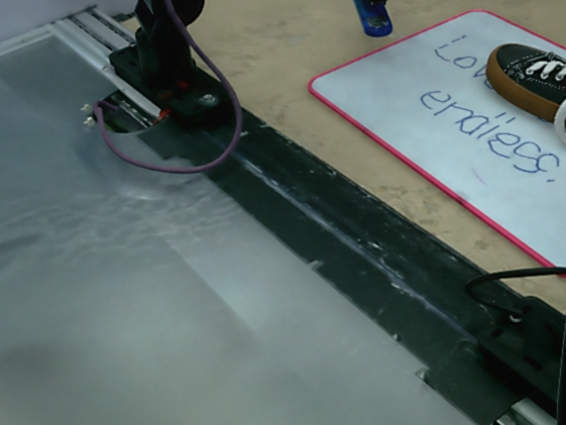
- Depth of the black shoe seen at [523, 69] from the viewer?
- 843mm
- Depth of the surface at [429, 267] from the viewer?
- 685mm
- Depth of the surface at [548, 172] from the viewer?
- 767mm
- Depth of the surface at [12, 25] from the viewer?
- 1069mm
